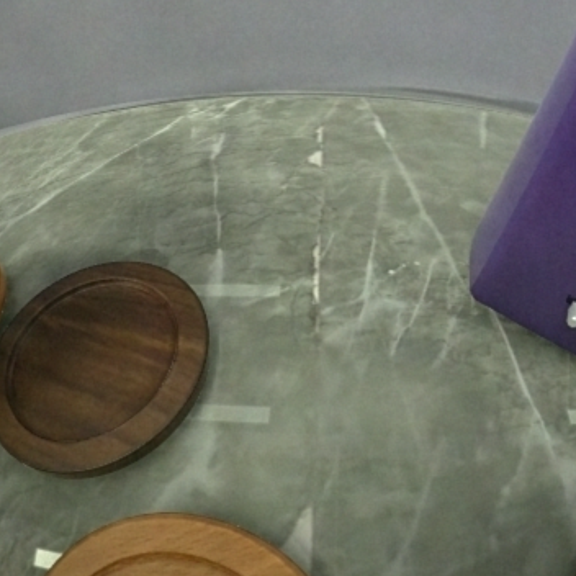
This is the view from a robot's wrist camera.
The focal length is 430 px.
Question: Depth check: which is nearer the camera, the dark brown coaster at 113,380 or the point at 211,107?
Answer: That's the dark brown coaster at 113,380.

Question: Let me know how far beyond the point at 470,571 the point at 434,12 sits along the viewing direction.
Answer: The gap is 180mm.

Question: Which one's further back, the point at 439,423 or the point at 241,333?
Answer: The point at 241,333.

